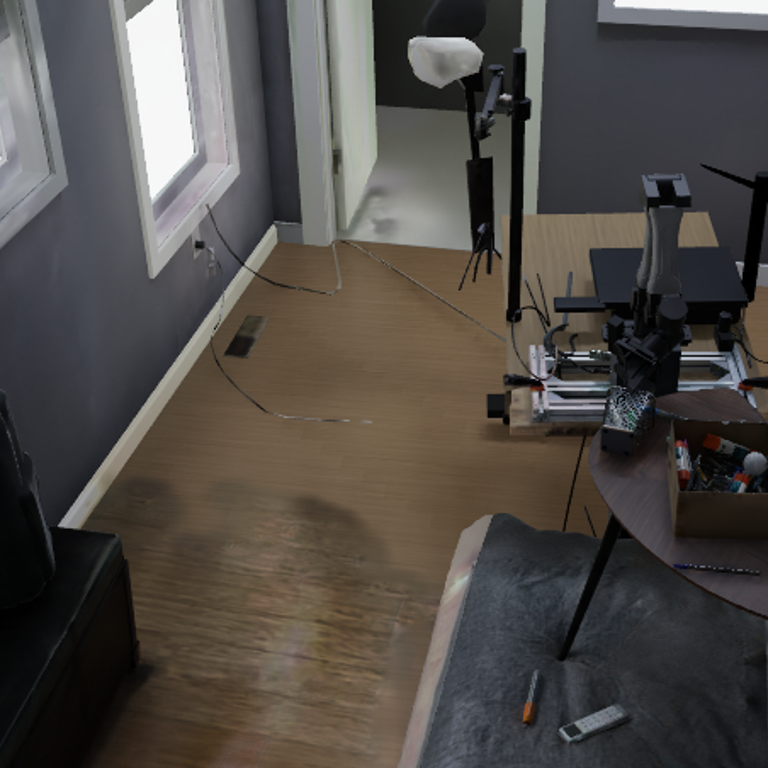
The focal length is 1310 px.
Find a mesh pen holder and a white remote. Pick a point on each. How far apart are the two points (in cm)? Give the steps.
Mesh pen holder: at (626, 440), depth ≈ 256.6 cm
White remote: at (593, 722), depth ≈ 263.5 cm
Offset in the image plane ≈ 57.3 cm
Depth offset = 263.5 - 256.6 = 6.9 cm
Distance = sqrt(offset in the image plane^2 + depth offset^2) = sqrt(57.3^2 + 6.9^2) = 57.7 cm
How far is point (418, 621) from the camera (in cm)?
359.7
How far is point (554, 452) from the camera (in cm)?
422.0
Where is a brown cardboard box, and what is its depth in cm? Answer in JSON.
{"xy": [738, 515], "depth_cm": 233.2}
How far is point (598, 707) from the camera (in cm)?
269.3
